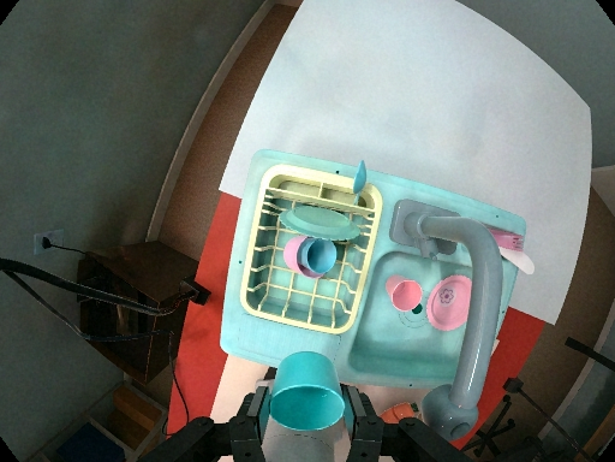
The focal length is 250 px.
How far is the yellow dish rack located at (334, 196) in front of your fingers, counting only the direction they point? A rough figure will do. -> about 16 cm
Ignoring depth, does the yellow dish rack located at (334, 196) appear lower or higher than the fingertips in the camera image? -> higher
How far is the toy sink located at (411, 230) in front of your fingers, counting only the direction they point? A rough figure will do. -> about 10 cm
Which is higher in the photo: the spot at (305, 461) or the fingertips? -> the fingertips
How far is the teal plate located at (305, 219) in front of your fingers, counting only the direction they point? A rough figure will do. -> about 11 cm
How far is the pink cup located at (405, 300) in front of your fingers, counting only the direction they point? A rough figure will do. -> about 18 cm
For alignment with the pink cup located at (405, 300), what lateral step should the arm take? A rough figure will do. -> 13 cm right
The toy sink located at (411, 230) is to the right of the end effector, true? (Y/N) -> Y
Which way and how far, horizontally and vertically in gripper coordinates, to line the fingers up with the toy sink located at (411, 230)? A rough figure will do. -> 10 cm right and 12 cm up
